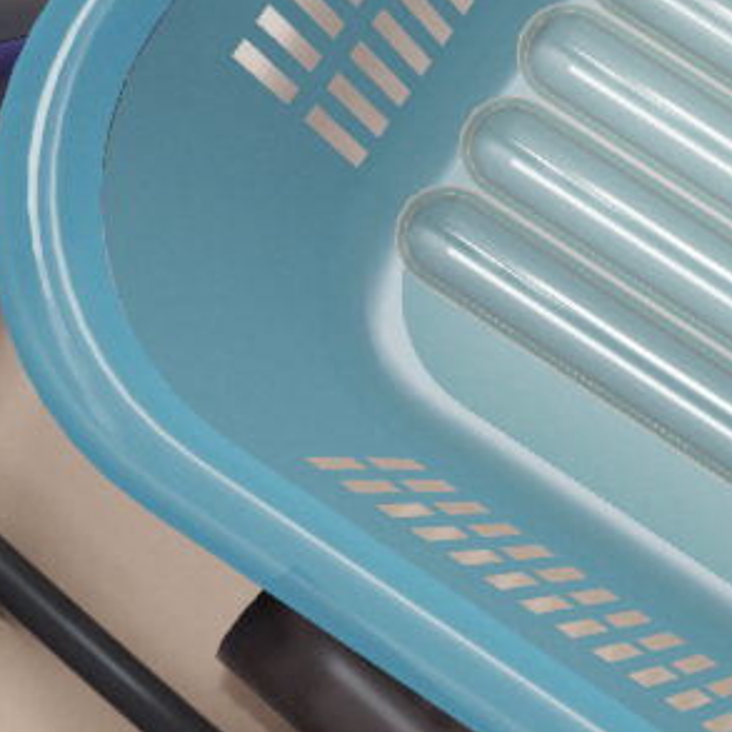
**Estimate depth: the spot at pixel <28, 535>.
(A) 470 mm (B) 328 mm**
A

**If I drew a straight line from the spot at pixel <28, 535> to the spot at pixel <261, 66>, how long would it be?
(A) 60 mm (B) 33 mm (C) 10 mm (D) 19 mm**
A

**What distance is the spot at pixel <126, 535> from the camera at?
(A) 469 mm (B) 236 mm**
A

**How far does the spot at pixel <388, 710> lie from the point of view of this shot?
(A) 450 mm (B) 682 mm (C) 297 mm**
A

**From this vantage point, how far off is the spot at pixel <36, 538>?
(A) 262 mm (B) 470 mm (C) 845 mm (D) 1518 mm**
B

